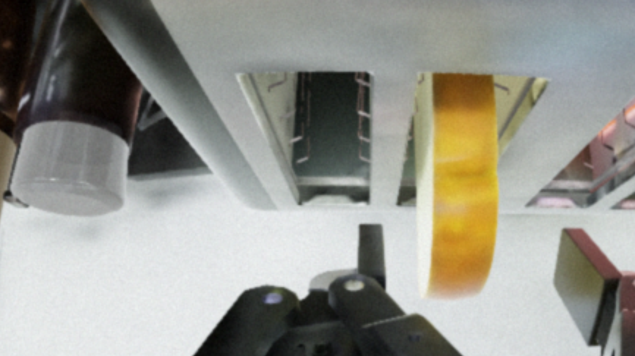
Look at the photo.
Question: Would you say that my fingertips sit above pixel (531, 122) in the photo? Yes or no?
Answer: No.

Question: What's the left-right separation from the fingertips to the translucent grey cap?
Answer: 20.6 centimeters left or so.

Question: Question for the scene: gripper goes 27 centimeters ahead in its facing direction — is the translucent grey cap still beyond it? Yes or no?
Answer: No

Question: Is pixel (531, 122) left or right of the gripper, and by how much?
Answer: Close to 1.9 centimeters right.

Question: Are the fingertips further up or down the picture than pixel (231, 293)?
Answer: The fingertips are further up in the picture.

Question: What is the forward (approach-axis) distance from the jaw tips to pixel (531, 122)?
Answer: 0.8 centimeters or so.

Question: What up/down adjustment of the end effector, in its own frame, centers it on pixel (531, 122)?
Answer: I'd say 4.0 centimeters up.

